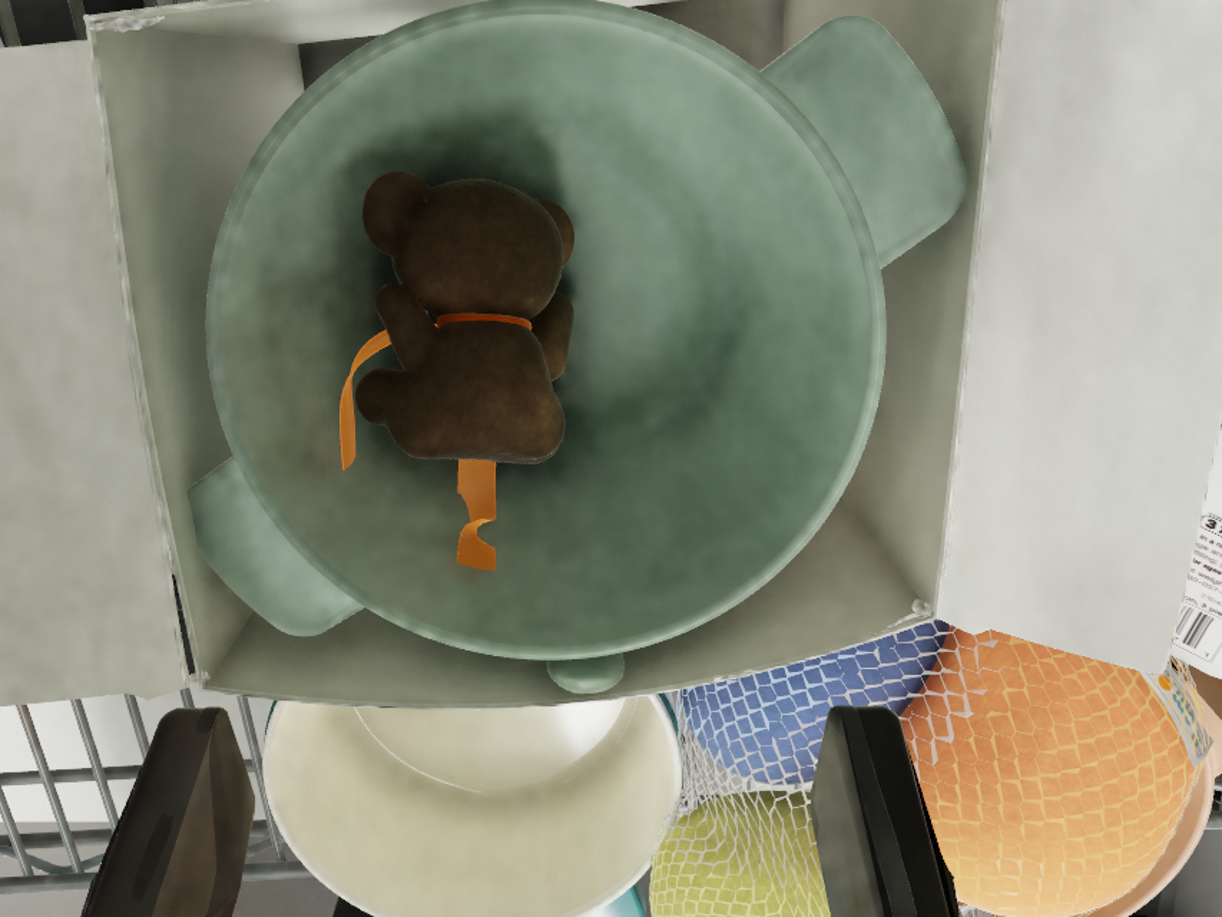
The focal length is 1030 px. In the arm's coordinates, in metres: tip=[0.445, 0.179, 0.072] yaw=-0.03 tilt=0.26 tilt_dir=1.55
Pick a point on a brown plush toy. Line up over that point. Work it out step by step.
Brown plush toy: at (444, 390)
Going straight down, the gripper lands at: (550, 447)
Gap right in the image ≈ -0.021 m
Gap up in the image ≈ 0.016 m
Image right, in the arm's axes = (cos(yaw), sin(yaw)) = (cos(-0.03), sin(-0.03)) = (1.000, -0.030)
Image up, in the arm's axes = (-sin(yaw), cos(yaw)) = (0.030, 1.000)
Move = gap right × image right + gap up × image up = -0.021 × (1.000, -0.030) + 0.016 × (0.030, 1.000) = (-0.021, 0.017) m
Goal = tip + move = (0.445, 0.179) + (-0.021, 0.017) = (0.424, 0.196) m
Distance to move = √((-0.021)² + 0.017²) = 0.027 m
Already lined up (within 0.02 m)? 0.027 ≥ 0.02, so no
